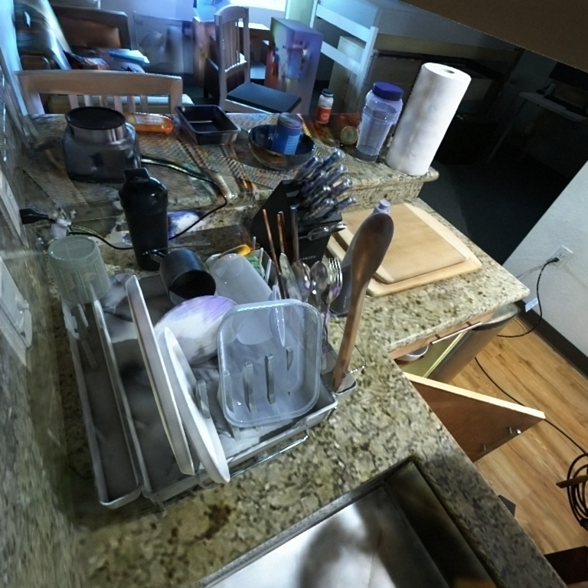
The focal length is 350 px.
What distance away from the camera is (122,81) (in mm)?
1093

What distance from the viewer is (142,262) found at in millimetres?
782

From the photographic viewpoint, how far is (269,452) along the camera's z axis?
0.58 meters

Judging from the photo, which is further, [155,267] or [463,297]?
[463,297]

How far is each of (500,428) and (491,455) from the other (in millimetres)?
729

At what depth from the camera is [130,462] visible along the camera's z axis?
487mm

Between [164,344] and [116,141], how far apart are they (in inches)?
23.77

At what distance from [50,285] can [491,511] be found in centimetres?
92.1

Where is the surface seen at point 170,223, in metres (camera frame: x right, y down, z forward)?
(-0.309, -0.175, 0.881)

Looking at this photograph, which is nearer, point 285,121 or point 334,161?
point 334,161

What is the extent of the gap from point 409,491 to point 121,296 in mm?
666

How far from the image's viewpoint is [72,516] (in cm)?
46.8

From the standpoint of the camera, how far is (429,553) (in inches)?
25.71

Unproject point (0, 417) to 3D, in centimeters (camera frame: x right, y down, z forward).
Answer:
(-26.9, 11.3, 32.3)

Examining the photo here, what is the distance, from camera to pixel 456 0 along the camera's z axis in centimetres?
13.0

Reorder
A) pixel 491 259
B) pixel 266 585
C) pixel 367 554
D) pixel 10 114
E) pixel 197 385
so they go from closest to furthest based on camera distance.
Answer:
pixel 197 385 < pixel 266 585 < pixel 367 554 < pixel 10 114 < pixel 491 259

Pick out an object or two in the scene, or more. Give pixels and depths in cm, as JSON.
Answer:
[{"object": "clear plastic container", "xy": [243, 330], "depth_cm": 54.0}, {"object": "blue can", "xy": [286, 140], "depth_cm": 97.6}, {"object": "knife", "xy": [306, 187], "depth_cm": 71.1}, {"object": "white paper towel roll", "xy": [444, 95], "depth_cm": 96.7}, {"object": "wooden spoon", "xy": [371, 240], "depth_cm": 47.5}]

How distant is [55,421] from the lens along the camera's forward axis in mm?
507
